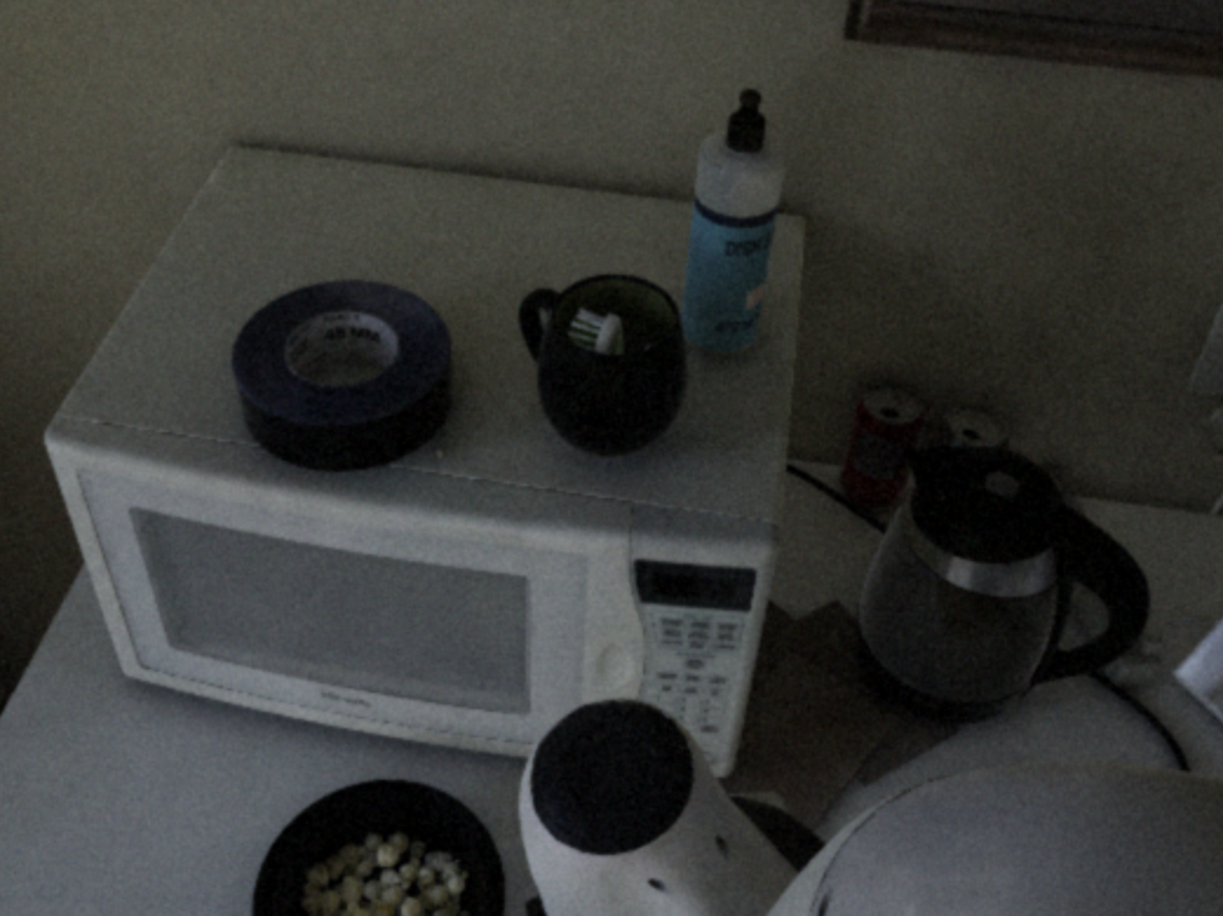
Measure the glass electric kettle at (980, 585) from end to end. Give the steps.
Actual size ≈ 21.1 cm
Endpoints: (878, 551), (1140, 638)
Size in pixels = sqrt((1140 - 878)^2 + (638 - 551)^2) = 276 px
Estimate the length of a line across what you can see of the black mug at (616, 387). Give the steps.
Actual size ≈ 12.6 cm
Endpoints: (589, 277), (633, 453)
Size in pixels = sqrt((633 - 589)^2 + (453 - 277)^2) = 181 px
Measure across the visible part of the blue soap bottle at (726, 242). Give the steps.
Actual size ≈ 5.9 cm
Endpoints: (690, 237), (770, 248)
Size in pixels = sqrt((770 - 690)^2 + (248 - 237)^2) = 81 px
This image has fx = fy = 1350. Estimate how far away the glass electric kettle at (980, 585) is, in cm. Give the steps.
Distance from the camera = focal length * actual size / size in pixels = 1350 * 21.1 / 276 = 103.2 cm
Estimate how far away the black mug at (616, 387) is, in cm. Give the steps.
Distance from the camera = focal length * actual size / size in pixels = 1350 * 12.6 / 181 = 94.0 cm
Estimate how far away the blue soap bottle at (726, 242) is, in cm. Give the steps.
Distance from the camera = focal length * actual size / size in pixels = 1350 * 5.9 / 81 = 98.3 cm
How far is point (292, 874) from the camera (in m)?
1.015
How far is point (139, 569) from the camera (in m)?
1.044
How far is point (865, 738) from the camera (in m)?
1.147
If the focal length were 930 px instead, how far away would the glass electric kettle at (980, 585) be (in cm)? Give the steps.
Distance from the camera = focal length * actual size / size in pixels = 930 * 21.1 / 276 = 71.1 cm
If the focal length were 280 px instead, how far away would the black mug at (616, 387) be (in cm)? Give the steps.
Distance from the camera = focal length * actual size / size in pixels = 280 * 12.6 / 181 = 19.5 cm
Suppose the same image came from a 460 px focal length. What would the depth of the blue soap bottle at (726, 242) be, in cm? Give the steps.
Distance from the camera = focal length * actual size / size in pixels = 460 * 5.9 / 81 = 33.5 cm
